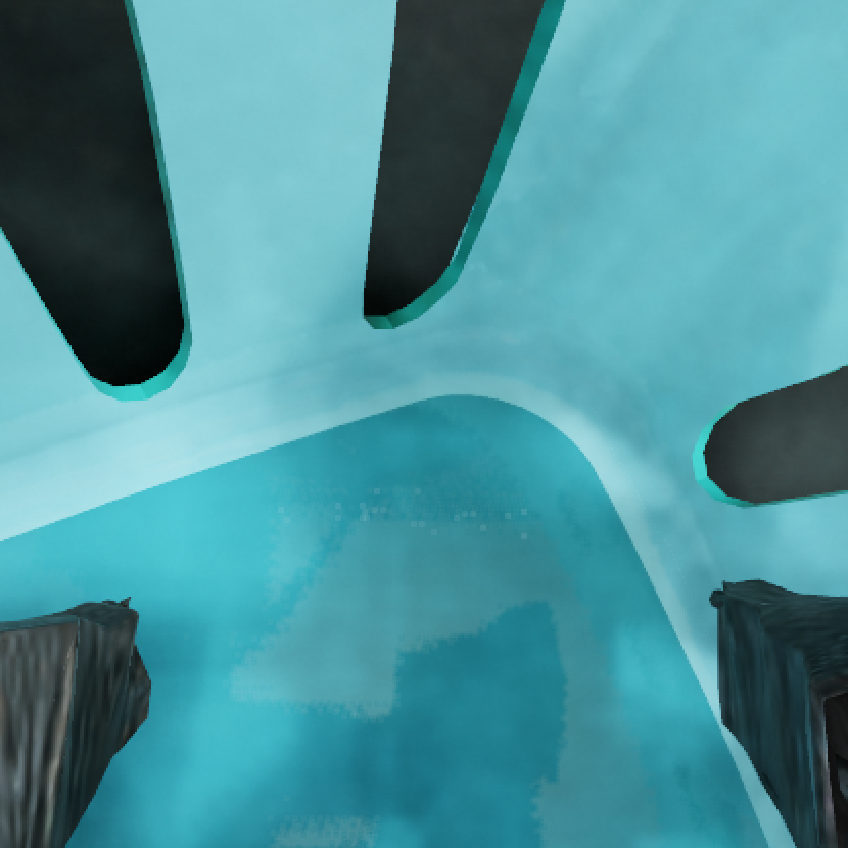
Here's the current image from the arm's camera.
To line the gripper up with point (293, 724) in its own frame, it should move 1.7 centimetres left and 1.8 centimetres down.
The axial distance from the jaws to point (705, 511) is 2.8 centimetres.
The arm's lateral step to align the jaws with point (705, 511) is 3.4 centimetres right.
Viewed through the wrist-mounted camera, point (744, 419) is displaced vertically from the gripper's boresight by 1.0 centimetres up.
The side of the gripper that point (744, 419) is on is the right.
